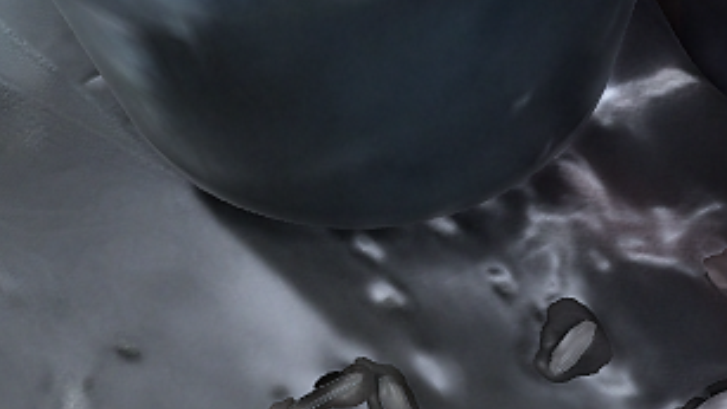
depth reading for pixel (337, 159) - 19.9 inches
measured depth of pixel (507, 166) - 21.3 inches
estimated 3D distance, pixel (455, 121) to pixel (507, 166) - 2.3 inches
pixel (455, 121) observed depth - 19.2 inches
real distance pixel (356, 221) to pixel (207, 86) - 4.1 inches
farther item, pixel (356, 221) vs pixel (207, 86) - pixel (356, 221)
